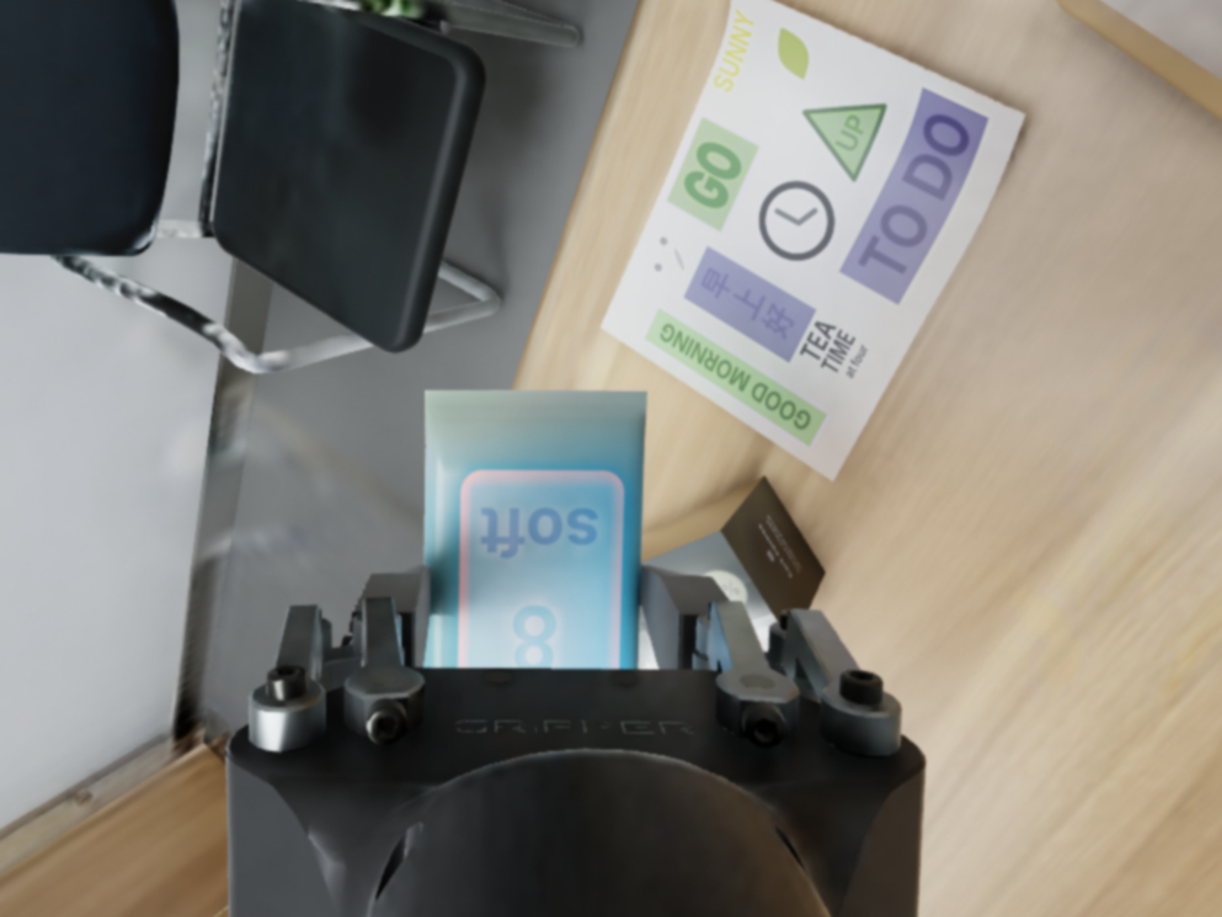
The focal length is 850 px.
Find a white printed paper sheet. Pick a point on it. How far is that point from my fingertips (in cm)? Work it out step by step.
Where the fingertips would meet: at (532, 573), depth ≈ 23.0 cm
White printed paper sheet: at (829, 128), depth ≈ 39.3 cm
Forward = object depth − fingertip depth = 39.3 − 23.0 = 16.3 cm
Right of the fingertips ≈ 14.6 cm
Down from the fingertips ≈ -17.1 cm
Straight-line distance = √(forward² + right² + down²) = √(16.3² + 14.6² + (-17.1)²) = 27.8 cm
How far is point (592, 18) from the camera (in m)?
1.263
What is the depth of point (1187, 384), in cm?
34.1
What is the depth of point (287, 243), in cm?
119.9
